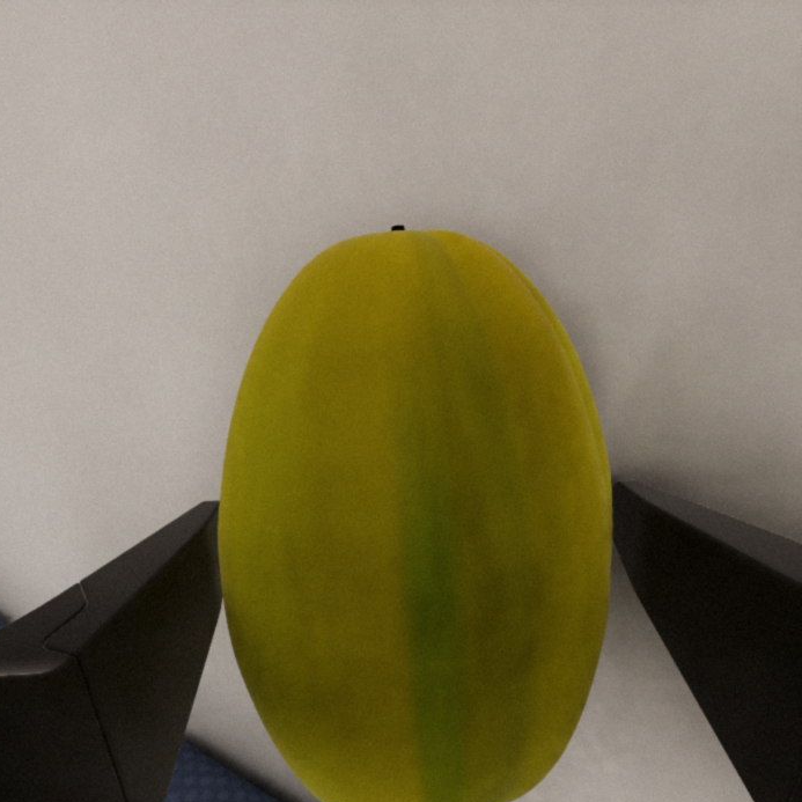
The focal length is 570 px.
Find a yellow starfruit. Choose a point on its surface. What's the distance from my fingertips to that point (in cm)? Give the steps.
Where the fingertips would meet: pixel (417, 515), depth ≈ 11.4 cm
Yellow starfruit: pixel (438, 373), depth ≈ 7.1 cm
Forward = object depth - fingertip depth = 7.1 - 11.4 = -4.3 cm
Right of the fingertips ≈ -0.2 cm
Down from the fingertips ≈ -2.3 cm
Distance = √(forward² + right² + down²) = √((-4.3)² + (-0.2)² + (-2.3)²) = 4.9 cm
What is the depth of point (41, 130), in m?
0.167
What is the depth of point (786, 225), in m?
0.095
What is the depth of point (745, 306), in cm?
10.0
